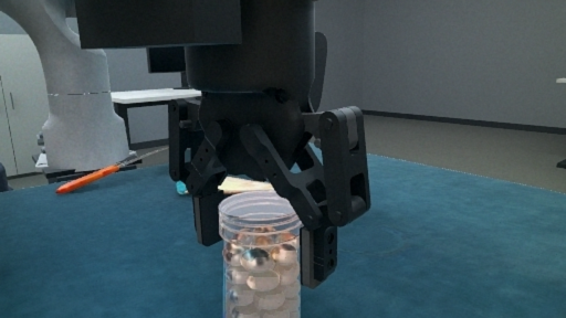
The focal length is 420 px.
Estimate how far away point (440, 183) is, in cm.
64.5
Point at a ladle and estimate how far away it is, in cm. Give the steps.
Position in the image: (101, 173)
Opposite edges: (55, 192), (165, 146)
Apparent size = √((165 − 55)² + (192 − 146)²) = 119 px
Physical size ≈ 19.1 cm
Depth = focal length × physical size ÷ apparent size = 420 × 19.1 ÷ 119 = 67.4 cm
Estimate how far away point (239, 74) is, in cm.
21.0
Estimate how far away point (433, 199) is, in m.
0.576
